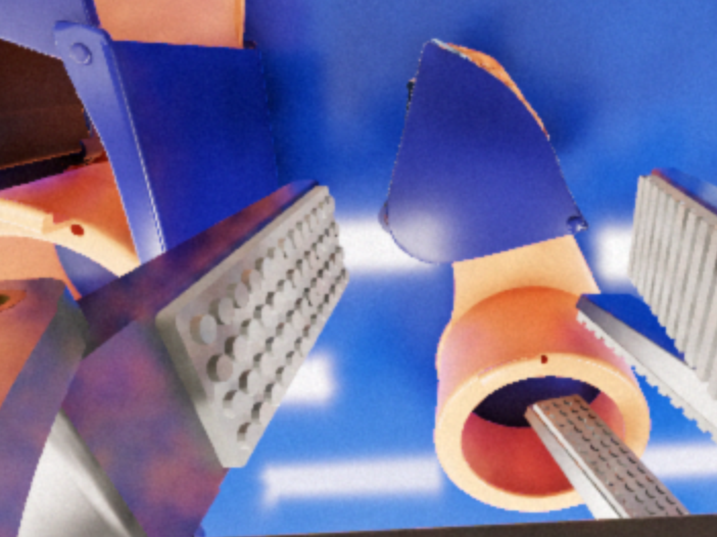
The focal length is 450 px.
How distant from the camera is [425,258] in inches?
4.26

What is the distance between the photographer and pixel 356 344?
0.196m

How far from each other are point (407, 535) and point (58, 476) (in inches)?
1.37

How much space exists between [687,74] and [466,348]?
0.372ft

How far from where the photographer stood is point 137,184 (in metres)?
0.115

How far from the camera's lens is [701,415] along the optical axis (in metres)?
0.081

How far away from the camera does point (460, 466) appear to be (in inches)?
5.88

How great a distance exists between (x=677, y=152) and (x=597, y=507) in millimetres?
119

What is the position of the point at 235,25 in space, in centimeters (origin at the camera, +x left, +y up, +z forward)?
(2.8, 6.6, 15.7)

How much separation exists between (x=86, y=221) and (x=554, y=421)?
5.47 inches

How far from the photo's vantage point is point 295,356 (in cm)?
7.5

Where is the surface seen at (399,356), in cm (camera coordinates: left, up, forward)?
(-2.2, -3.9, 19.4)

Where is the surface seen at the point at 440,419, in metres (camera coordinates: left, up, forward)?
(-0.029, -0.051, 0.143)

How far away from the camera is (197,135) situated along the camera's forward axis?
0.427 ft

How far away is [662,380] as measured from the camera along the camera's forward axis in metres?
0.091

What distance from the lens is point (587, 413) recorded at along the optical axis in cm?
13.5

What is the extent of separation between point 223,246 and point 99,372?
25mm
